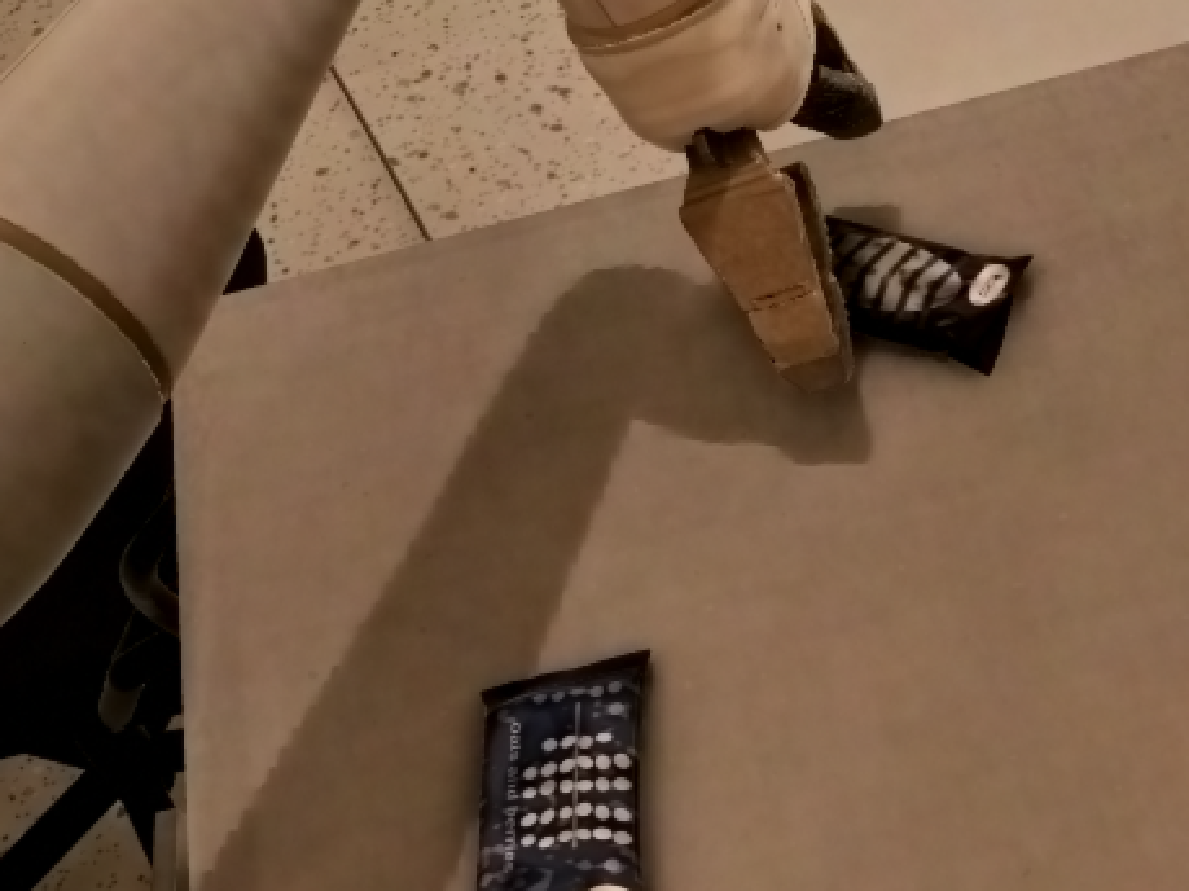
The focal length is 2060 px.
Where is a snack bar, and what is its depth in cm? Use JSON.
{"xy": [540, 881], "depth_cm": 73.4}
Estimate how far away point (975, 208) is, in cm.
94.9
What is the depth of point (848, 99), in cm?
88.4
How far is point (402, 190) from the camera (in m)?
2.33
